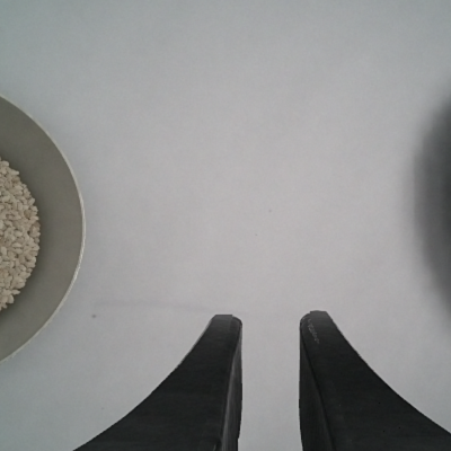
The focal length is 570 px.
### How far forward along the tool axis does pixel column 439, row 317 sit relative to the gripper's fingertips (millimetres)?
238 mm

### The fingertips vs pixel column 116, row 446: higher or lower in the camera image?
higher

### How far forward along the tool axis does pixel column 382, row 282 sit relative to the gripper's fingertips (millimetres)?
232 mm

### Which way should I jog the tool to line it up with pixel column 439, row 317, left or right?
right

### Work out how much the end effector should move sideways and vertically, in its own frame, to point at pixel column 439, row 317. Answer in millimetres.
116 mm to the right, then 128 mm down

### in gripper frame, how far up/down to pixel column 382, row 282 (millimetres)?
97 mm down

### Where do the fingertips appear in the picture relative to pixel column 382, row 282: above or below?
below

